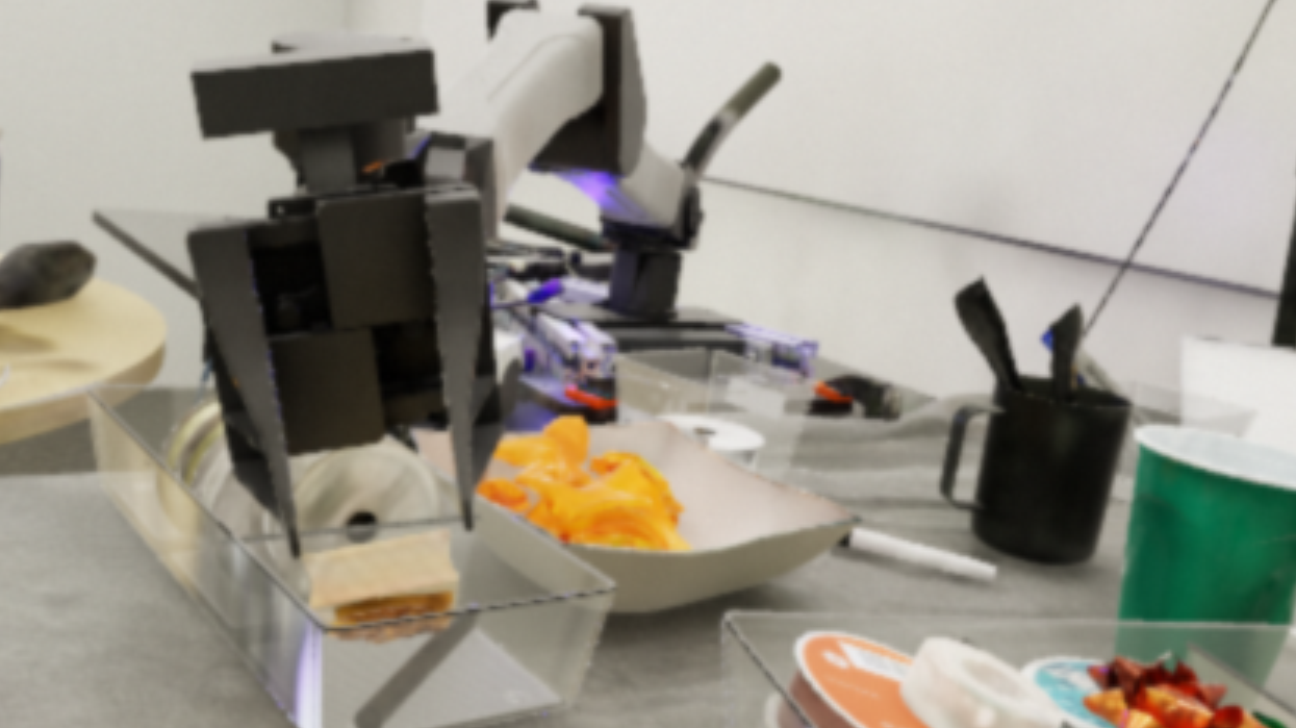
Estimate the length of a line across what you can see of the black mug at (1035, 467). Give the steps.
Physical size ≈ 10.1 cm
Endpoints: (946, 445), (1112, 487)
Size in the image = √((1112 - 946)² + (487 - 445)²) = 171 px
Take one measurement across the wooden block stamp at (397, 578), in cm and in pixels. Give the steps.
Physical size ≈ 4.8 cm
Endpoints: (312, 594), (454, 568)
Size in the image = √((454 - 312)² + (594 - 568)²) = 144 px
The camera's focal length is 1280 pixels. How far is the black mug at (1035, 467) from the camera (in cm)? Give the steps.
Depth = focal length × physical size / size in the image = 1280 × 10.1 / 171 = 75.6 cm
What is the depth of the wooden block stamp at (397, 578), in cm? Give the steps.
Depth = focal length × physical size / size in the image = 1280 × 4.8 / 144 = 42.7 cm
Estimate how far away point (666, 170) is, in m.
1.05
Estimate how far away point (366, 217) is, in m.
0.48
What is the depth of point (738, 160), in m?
2.15
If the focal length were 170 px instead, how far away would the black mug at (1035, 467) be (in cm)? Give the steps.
Depth = focal length × physical size / size in the image = 170 × 10.1 / 171 = 10.0 cm
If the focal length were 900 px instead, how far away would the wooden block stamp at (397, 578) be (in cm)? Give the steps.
Depth = focal length × physical size / size in the image = 900 × 4.8 / 144 = 30.0 cm
